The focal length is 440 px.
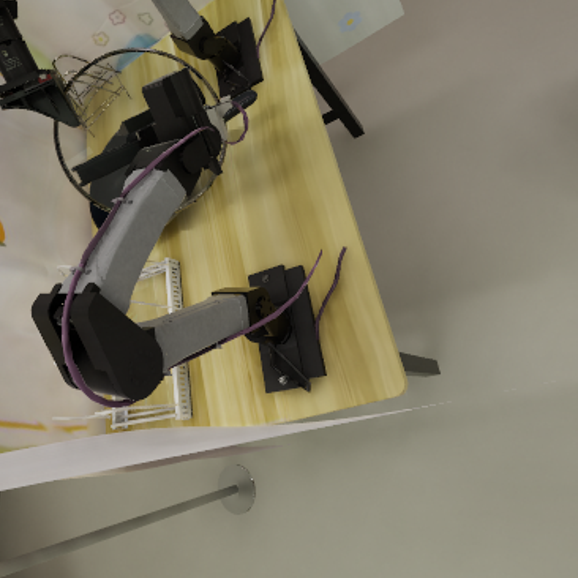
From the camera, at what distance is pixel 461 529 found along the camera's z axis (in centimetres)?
131.9

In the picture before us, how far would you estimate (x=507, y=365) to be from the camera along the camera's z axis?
4.330 ft

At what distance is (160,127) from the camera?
0.534 meters

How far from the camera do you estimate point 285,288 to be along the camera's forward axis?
782 millimetres

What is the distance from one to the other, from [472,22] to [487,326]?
3.338 feet

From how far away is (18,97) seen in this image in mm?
610

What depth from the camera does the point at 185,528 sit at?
1.677 meters

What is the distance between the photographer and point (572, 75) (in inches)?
52.71

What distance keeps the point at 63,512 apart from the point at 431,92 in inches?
89.10

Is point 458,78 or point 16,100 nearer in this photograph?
point 16,100

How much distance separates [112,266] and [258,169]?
51.1 centimetres

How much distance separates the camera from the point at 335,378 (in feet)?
2.423

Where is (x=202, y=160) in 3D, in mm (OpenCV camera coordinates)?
(-118, -171, 535)

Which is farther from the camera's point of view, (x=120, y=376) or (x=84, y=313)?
(x=120, y=376)

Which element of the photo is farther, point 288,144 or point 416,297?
point 416,297

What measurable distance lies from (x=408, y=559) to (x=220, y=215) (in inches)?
42.51

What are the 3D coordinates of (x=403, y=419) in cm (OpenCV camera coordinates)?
(30.4, 35.3, 141.4)
